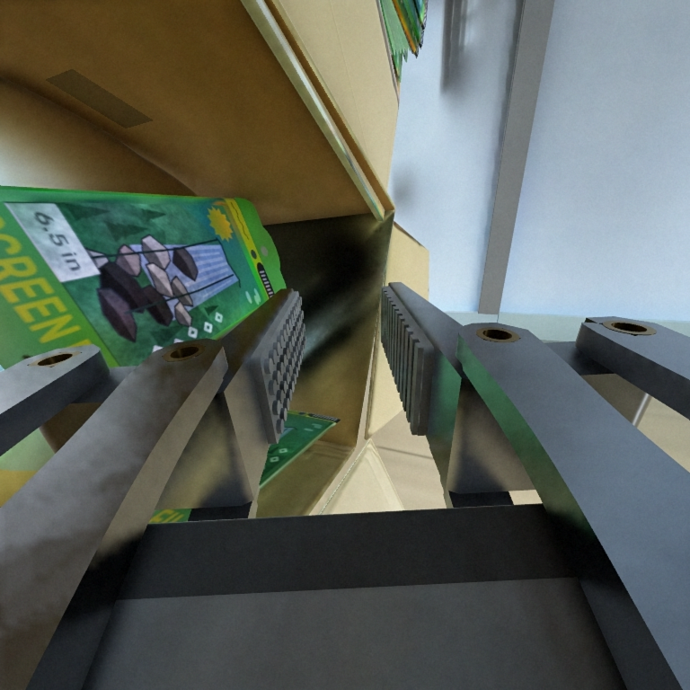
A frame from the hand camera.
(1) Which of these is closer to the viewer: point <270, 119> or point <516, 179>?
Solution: point <270, 119>
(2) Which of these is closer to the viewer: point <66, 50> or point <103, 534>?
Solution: point <103, 534>
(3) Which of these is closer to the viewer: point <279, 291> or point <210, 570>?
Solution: point <210, 570>
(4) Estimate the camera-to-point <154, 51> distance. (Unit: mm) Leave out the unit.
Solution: 109
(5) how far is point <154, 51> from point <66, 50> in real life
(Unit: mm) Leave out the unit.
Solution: 36
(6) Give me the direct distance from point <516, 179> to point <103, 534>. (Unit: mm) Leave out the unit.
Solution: 1048
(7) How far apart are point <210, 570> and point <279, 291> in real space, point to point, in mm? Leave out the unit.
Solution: 86
